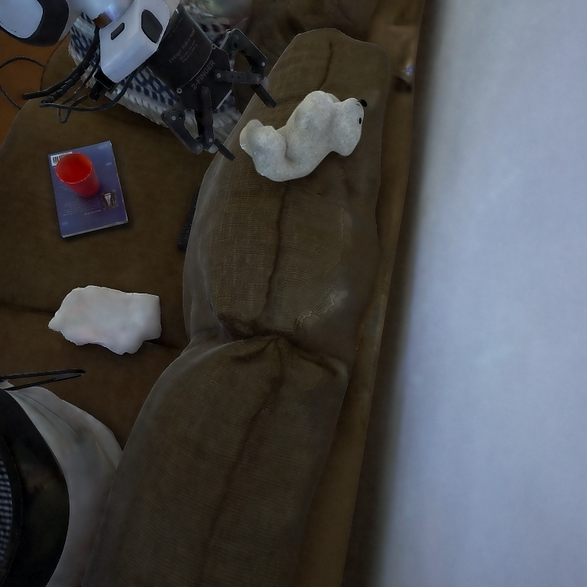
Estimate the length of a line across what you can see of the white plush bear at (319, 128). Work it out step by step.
Actual span ≈ 16.7 cm
Edge pixels: (252, 159), (362, 109)
Span in the image = √((362 − 252)² + (159 − 109)²) = 121 px
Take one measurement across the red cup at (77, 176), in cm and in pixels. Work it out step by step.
Actual span ≈ 7.8 cm
Edge pixels: (69, 187), (90, 161)
Span in the image = √((90 − 69)² + (187 − 161)²) = 33 px
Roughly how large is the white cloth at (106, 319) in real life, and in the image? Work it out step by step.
Actual span ≈ 21.7 cm
Edge pixels: (55, 312), (161, 328)
Span in the image = √((161 − 55)² + (328 − 312)²) = 107 px
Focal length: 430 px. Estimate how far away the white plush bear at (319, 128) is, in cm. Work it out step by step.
Distance from the camera = focal length × actual span ÷ span in the image = 430 × 16.7 ÷ 121 = 59.3 cm
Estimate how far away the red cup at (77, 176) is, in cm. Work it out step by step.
Distance from the camera = focal length × actual span ÷ span in the image = 430 × 7.8 ÷ 33 = 101.6 cm
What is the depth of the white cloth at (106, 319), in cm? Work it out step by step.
Distance from the camera = focal length × actual span ÷ span in the image = 430 × 21.7 ÷ 107 = 87.2 cm
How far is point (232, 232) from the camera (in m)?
0.64
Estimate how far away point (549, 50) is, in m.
0.31
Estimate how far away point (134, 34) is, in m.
0.41
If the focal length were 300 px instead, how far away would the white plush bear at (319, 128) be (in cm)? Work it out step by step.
Distance from the camera = focal length × actual span ÷ span in the image = 300 × 16.7 ÷ 121 = 41.4 cm
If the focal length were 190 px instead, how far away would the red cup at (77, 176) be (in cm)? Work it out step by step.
Distance from the camera = focal length × actual span ÷ span in the image = 190 × 7.8 ÷ 33 = 44.9 cm
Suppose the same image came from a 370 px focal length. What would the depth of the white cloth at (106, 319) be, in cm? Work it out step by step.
Distance from the camera = focal length × actual span ÷ span in the image = 370 × 21.7 ÷ 107 = 75.0 cm
